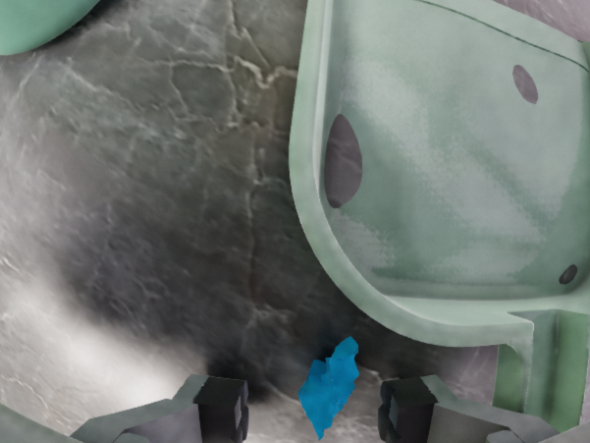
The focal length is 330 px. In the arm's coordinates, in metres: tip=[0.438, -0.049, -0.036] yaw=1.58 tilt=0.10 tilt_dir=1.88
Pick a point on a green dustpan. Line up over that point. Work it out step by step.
Green dustpan: pixel (521, 185)
Spot straight below the gripper: (312, 395)
Gap right in the image ≈ 0.071 m
Gap up in the image ≈ 0.062 m
Image right, in the arm's axes = (cos(yaw), sin(yaw)) = (cos(1.58), sin(1.58)) = (-0.009, 1.000)
Image up, in the arm's axes = (-sin(yaw), cos(yaw)) = (-1.000, -0.009)
Move = gap right * image right + gap up * image up = 0.071 * (-0.009, 1.000) + 0.062 * (-1.000, -0.009) = (-0.063, 0.070) m
Goal = tip + move = (0.438, -0.049) + (-0.063, 0.070) = (0.375, 0.021) m
Distance to move = sqrt((-0.063)^2 + 0.070^2) = 0.094 m
Lined up before the move (within 0.02 m)? 0.094 >= 0.02, so no
